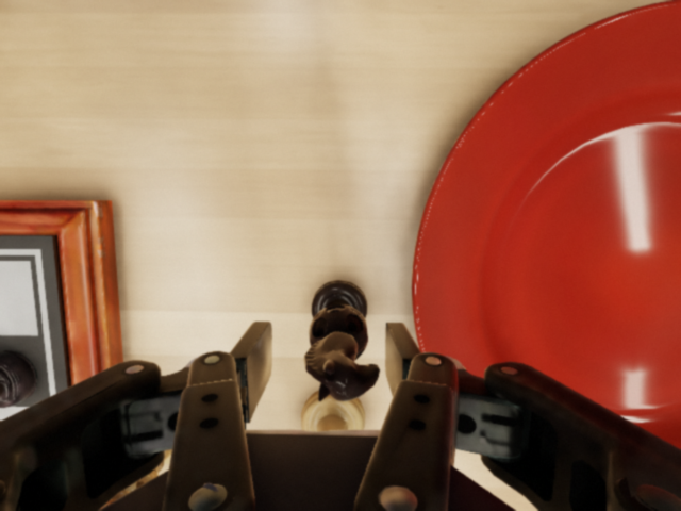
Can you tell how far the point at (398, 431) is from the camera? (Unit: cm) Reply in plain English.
The point at (398, 431) is at a depth of 6.5 cm.
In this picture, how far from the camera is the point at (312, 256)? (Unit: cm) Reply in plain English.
The estimated depth of the point at (312, 256) from the camera is 20.9 cm.
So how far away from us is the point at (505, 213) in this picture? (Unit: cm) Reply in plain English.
In this image, the depth of the point at (505, 213) is roughly 20.0 cm.
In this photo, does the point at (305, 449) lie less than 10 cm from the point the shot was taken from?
yep
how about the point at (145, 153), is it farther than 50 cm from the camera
nope
